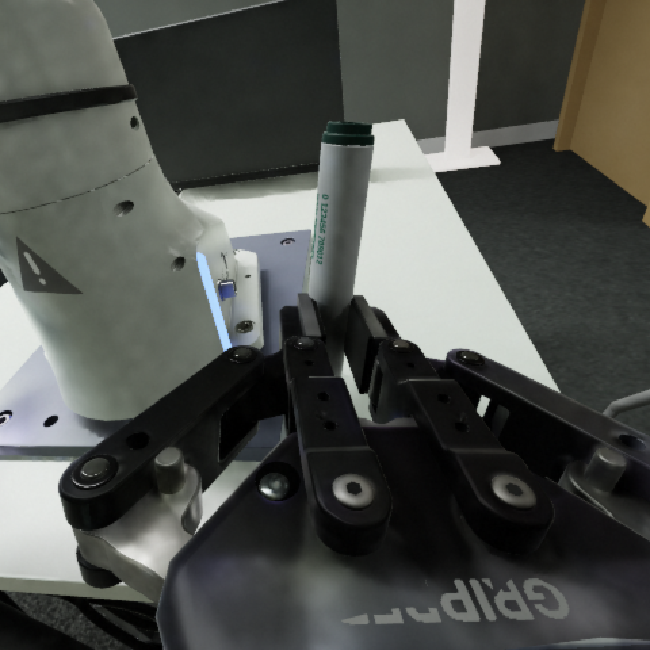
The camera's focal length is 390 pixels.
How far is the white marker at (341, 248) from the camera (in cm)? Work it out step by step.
Physical size ≈ 1.6 cm
Edge pixels: (312, 245), (358, 250)
Apparent size = sqrt((358 - 312)^2 + (250 - 245)^2) = 46 px
Depth = focal length * physical size / apparent size = 390 * 1.6 / 46 = 13.6 cm
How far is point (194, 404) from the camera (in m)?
0.090
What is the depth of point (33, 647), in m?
0.424
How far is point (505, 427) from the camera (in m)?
0.102
